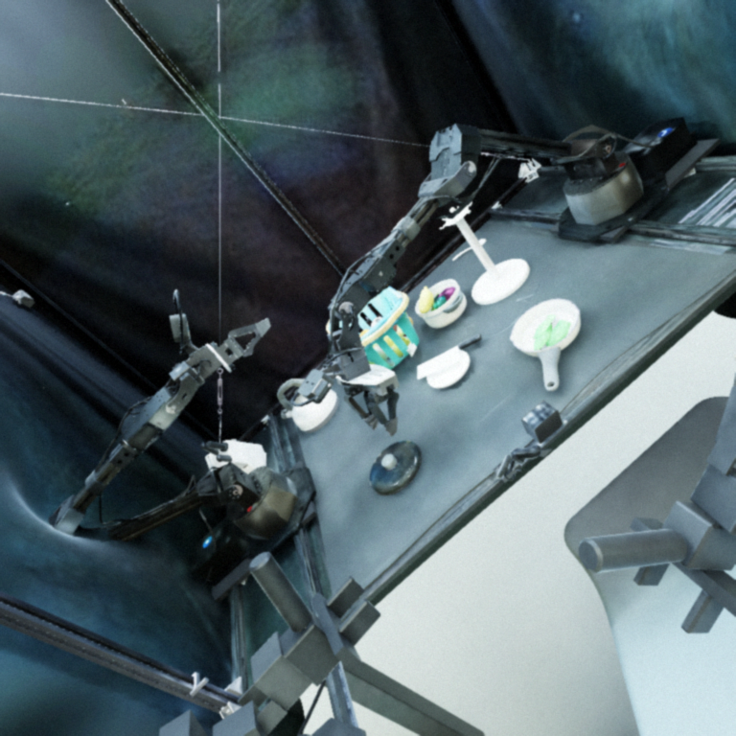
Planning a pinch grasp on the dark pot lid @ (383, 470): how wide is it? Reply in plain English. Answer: The dark pot lid @ (383, 470): about 0.112 m.
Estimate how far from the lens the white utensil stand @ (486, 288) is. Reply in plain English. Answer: The white utensil stand @ (486, 288) sits about 1.048 m away.
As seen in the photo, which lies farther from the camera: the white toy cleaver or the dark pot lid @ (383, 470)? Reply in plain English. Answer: The white toy cleaver.
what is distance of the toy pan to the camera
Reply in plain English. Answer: Approximately 0.846 m.
